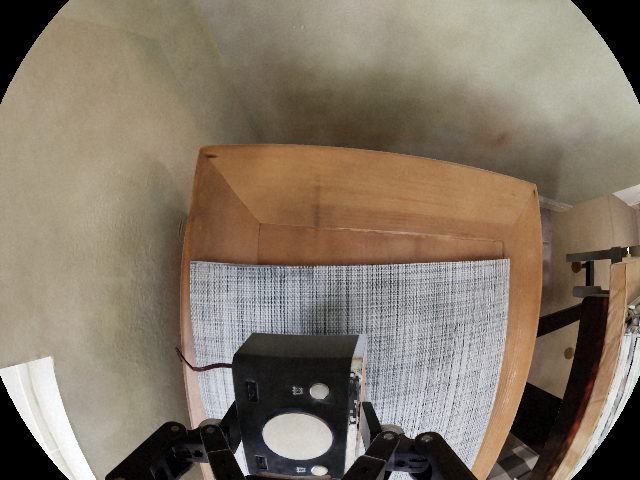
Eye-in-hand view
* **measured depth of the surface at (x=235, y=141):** 49.4 cm
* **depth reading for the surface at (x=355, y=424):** 10.5 cm
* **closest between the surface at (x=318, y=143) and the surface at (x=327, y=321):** The surface at (x=327, y=321)
